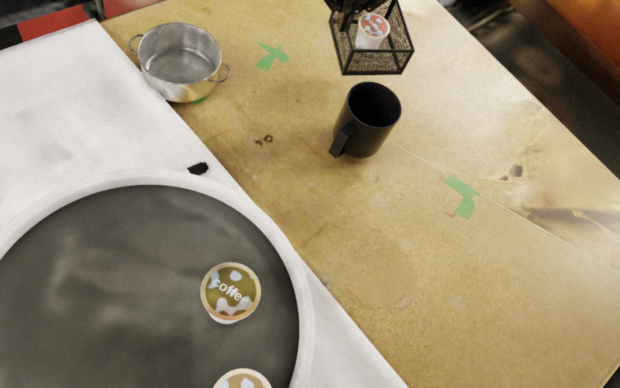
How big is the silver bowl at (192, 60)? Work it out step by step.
Actual size ≈ 12.8 cm
Opposite edges: (162, 23), (199, 98)
Size in the image = sqrt((199 - 162)^2 + (98 - 23)^2) = 84 px
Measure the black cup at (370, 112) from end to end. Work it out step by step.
Actual size ≈ 12.2 cm
Opposite edges: (349, 160), (383, 84)
Size in the image = sqrt((383 - 349)^2 + (160 - 84)^2) = 83 px
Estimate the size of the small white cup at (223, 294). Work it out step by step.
Actual size ≈ 5.1 cm
Opposite edges: (203, 305), (257, 278)
Size in the image = sqrt((257 - 203)^2 + (305 - 278)^2) = 60 px
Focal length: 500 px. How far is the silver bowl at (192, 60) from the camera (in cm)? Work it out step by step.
Distance = focal length * actual size / size in the image = 500 * 12.8 / 84 = 76.2 cm
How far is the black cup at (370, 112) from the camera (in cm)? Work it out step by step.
Distance = focal length * actual size / size in the image = 500 * 12.2 / 83 = 73.5 cm
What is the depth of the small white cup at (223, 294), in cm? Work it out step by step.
Distance = focal length * actual size / size in the image = 500 * 5.1 / 60 = 42.5 cm
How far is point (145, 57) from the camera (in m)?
0.77
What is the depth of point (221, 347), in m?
0.44
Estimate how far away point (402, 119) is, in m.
0.84
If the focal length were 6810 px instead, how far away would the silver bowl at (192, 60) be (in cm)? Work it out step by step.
Distance = focal length * actual size / size in the image = 6810 * 12.8 / 84 = 1037.7 cm
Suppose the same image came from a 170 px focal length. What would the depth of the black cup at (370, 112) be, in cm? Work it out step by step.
Distance = focal length * actual size / size in the image = 170 * 12.2 / 83 = 25.0 cm
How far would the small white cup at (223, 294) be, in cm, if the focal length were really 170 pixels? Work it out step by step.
Distance = focal length * actual size / size in the image = 170 * 5.1 / 60 = 14.4 cm
